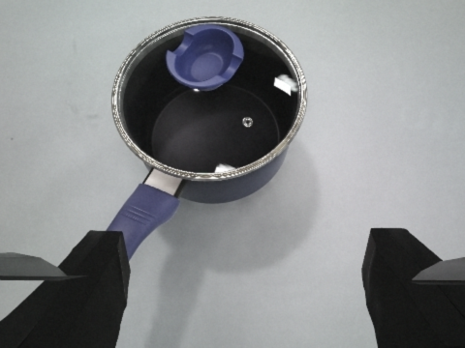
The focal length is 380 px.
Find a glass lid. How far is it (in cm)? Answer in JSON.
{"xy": [202, 94], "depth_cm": 30.3}
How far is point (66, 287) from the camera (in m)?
0.103
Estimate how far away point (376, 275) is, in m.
0.118
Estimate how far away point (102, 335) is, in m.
0.110
